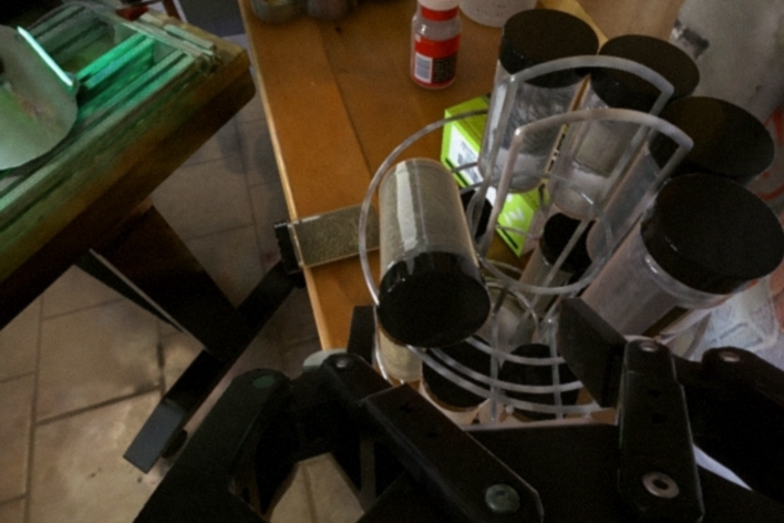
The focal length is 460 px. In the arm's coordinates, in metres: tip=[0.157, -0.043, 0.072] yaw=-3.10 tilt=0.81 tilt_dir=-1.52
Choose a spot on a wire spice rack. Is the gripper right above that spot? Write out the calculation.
Wire spice rack: at (503, 319)
Spot straight below the gripper: (450, 363)
Offset right in the image ≈ 0.065 m
Offset up in the image ≈ 0.076 m
Image right, in the arm's axes = (cos(yaw), sin(yaw)) = (cos(-3.10), sin(-3.10)) = (-0.999, -0.042)
Image up, in the arm's axes = (-sin(yaw), cos(yaw)) = (0.042, -0.999)
Move = offset right × image right + offset up × image up = 0.065 × (-0.999, -0.042) + 0.076 × (0.042, -0.999) = (-0.062, -0.079) m
Target = tip + move = (0.157, -0.043) + (-0.062, -0.079) = (0.095, -0.122) m
Length of the move = √((-0.062)² + (-0.079)²) = 0.100 m
Lined up (within 0.02 m)? 0.100 ≥ 0.02, so no
